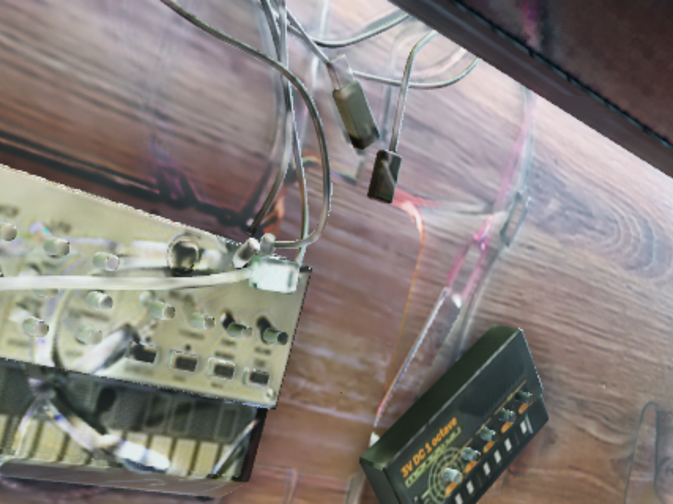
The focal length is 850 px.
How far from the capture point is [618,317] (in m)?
0.553

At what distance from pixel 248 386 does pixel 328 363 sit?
0.072 metres

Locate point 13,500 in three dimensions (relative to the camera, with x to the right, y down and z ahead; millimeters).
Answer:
(-119, 91, 311)

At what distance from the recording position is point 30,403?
28.8 centimetres

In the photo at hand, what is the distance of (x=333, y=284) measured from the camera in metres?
0.400

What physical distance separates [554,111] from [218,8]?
0.743ft

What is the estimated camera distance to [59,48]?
309mm

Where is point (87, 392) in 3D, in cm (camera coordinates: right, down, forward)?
(-8.8, 5.0, 30.1)

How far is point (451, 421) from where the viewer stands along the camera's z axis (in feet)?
1.412

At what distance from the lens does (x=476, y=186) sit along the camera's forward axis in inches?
18.01

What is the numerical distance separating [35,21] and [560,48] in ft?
0.688

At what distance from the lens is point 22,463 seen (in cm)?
29.4

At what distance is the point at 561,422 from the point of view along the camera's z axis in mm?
523

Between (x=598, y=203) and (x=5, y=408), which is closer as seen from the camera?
(x=5, y=408)

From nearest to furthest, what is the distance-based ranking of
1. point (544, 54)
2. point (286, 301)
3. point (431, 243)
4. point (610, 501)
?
point (286, 301), point (544, 54), point (431, 243), point (610, 501)

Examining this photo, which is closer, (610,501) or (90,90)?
(90,90)

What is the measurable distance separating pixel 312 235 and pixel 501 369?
0.193 meters

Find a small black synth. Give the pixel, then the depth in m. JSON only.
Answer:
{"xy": [421, 455], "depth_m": 0.419}
